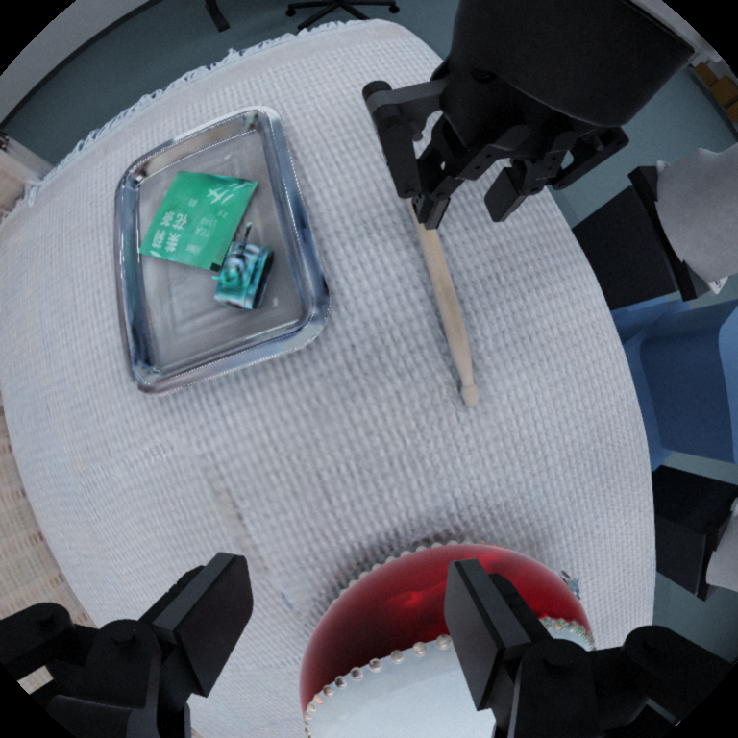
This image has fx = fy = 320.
Input: Depth of the wooden drumstick seen at (433, 249) from the viewer? Give it in cm. Number only.
Output: 23.4
Input: distance from the surface at (497, 189) to the wooden drumstick seen at (433, 249)? Give it in cm. Number only.
Output: 7.1
Input: Which is more close to camera, the surface at (707, 511) or the small teal toy tank seen at (237, 293)?
Output: small teal toy tank seen at (237, 293)
Input: Has the surface at (192, 290) got more than 10 centimetres of space between it and the camera? True or false?
Output: true
